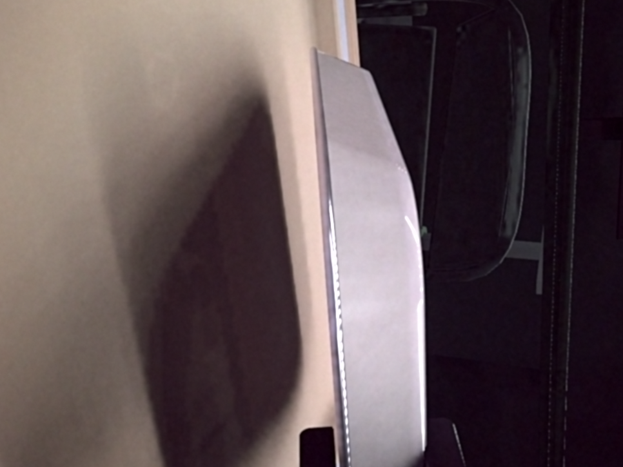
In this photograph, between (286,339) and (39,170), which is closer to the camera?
(39,170)

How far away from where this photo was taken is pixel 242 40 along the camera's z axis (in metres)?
0.254

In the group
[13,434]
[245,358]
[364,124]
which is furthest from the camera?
[245,358]

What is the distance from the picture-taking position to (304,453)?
16.9 centimetres

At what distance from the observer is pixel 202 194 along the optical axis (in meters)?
0.231

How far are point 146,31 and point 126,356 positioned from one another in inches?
3.25

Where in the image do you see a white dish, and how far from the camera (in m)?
[366,239], 0.146 m

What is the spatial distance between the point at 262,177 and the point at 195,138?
53 mm

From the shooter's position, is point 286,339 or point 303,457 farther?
point 286,339

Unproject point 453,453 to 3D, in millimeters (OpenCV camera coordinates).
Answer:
(30, 47, 165)

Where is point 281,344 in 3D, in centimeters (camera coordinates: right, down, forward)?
(-1.2, 4.3, 29.8)

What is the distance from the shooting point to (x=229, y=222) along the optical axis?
0.249 metres

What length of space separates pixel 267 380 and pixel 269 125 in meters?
0.094

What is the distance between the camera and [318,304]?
0.340 metres

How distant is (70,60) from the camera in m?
0.168

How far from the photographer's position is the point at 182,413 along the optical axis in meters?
0.223

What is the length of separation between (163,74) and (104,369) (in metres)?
0.079

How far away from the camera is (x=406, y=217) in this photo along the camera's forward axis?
0.152m
